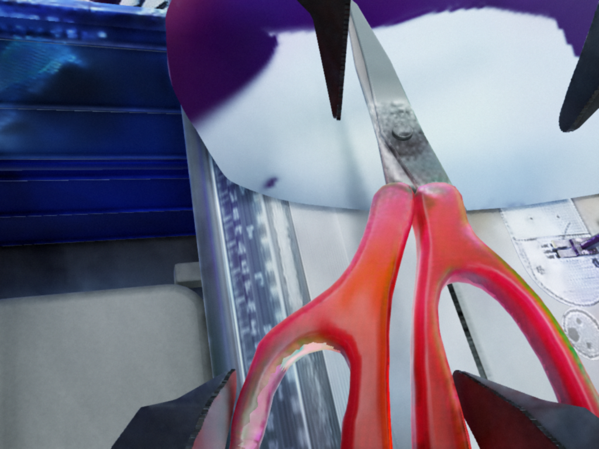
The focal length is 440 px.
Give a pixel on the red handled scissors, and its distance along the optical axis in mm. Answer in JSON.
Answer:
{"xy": [449, 256], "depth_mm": 129}

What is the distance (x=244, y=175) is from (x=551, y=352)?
0.512 ft

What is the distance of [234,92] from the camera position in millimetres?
249

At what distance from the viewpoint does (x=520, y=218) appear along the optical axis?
0.269 metres

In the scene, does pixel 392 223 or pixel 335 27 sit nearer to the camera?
pixel 335 27

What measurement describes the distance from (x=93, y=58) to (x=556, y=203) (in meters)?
0.505

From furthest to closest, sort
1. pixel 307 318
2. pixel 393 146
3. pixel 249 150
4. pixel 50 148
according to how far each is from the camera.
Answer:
1. pixel 50 148
2. pixel 249 150
3. pixel 393 146
4. pixel 307 318

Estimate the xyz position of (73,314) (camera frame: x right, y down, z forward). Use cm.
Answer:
(-30.9, 12.4, 60.2)

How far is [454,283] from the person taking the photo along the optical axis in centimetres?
23.2

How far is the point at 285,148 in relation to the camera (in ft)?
0.788

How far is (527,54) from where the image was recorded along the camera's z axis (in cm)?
35.7

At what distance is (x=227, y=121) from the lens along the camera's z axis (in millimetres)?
238

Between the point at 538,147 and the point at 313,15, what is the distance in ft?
0.866

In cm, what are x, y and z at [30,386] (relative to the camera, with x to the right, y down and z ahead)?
(-33.6, 20.2, 55.0)

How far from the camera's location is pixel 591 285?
25.9 centimetres

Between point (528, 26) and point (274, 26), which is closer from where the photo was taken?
point (274, 26)

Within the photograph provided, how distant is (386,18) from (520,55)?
0.117m

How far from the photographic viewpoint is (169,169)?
0.733m
